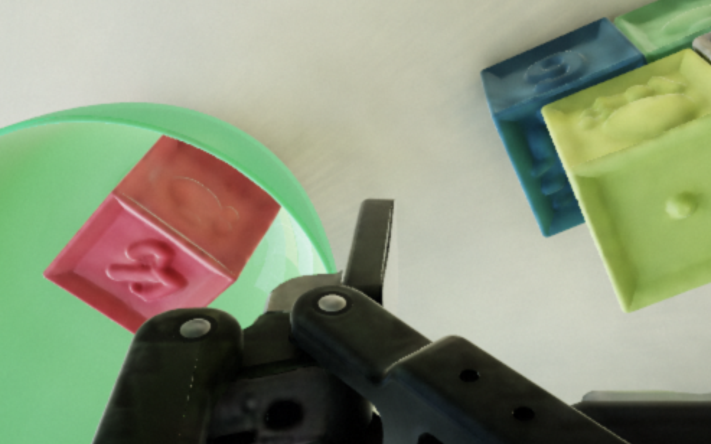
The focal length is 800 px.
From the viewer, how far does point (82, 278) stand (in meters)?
0.32

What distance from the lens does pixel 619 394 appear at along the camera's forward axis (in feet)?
0.33

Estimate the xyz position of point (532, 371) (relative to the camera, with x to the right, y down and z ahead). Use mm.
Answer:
(87, 73, 384)

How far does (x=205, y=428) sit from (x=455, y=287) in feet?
0.89

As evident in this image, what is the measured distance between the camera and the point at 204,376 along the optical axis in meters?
0.11

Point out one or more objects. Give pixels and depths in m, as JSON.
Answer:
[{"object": "dark blue toy block", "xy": [592, 43], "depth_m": 0.295}]

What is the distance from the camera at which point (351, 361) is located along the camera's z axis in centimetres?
10.7

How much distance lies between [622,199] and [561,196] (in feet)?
0.19

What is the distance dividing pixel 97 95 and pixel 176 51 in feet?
0.13

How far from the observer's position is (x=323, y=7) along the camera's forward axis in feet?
1.02

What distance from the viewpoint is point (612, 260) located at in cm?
23.1

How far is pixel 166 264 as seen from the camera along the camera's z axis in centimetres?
30.2

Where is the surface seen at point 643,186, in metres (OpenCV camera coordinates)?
(0.084, -0.010, 0.223)

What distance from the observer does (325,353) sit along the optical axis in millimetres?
111

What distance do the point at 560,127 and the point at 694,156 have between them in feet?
0.14
